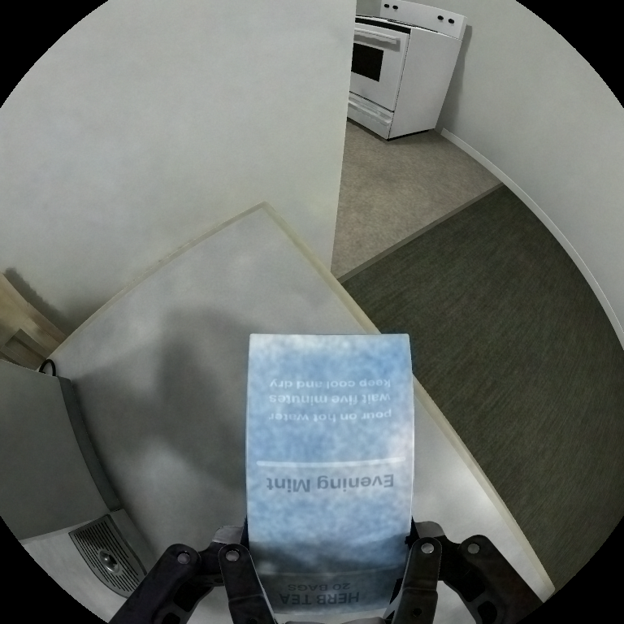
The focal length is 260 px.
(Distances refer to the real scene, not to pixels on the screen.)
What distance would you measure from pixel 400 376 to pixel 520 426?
1307 mm

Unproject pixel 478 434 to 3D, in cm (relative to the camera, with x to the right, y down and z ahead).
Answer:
(71.1, 52.1, 84.5)

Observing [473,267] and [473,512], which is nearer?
[473,512]

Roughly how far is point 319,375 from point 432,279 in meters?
1.179

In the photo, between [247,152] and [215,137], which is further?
[247,152]

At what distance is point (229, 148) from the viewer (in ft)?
1.124

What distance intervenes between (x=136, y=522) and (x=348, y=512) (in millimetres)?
264

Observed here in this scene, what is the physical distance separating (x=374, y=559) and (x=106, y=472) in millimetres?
285

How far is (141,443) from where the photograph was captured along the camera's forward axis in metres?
0.195

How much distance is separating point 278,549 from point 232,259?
0.262 meters

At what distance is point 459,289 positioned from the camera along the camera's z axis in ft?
3.590

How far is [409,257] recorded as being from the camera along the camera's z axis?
1.155m

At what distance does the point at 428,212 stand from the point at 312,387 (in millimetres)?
1480

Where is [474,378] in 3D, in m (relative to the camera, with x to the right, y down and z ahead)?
(0.705, 0.288, 0.938)

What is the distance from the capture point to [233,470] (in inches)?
7.52

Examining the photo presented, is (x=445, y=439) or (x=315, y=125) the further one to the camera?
(x=315, y=125)

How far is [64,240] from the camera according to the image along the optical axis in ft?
0.845

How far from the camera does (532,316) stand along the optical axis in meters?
1.040

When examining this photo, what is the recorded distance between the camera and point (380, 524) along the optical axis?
7.1cm

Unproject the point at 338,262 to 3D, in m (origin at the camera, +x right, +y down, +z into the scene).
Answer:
(0.120, -0.226, 1.144)

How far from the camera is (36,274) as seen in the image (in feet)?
0.813

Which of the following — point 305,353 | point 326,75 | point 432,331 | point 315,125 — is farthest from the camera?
point 432,331

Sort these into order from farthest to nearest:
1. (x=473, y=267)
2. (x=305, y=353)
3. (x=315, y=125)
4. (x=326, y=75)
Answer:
(x=473, y=267), (x=315, y=125), (x=326, y=75), (x=305, y=353)
